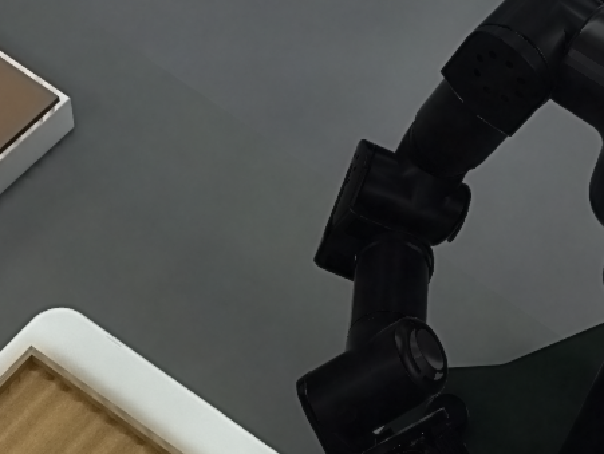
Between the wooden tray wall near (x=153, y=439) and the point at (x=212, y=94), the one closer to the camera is the wooden tray wall near (x=153, y=439).
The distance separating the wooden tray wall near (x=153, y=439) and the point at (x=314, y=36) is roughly 4.9 ft.
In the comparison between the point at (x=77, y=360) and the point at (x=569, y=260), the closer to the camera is the point at (x=77, y=360).
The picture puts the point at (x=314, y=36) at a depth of 9.5 ft.
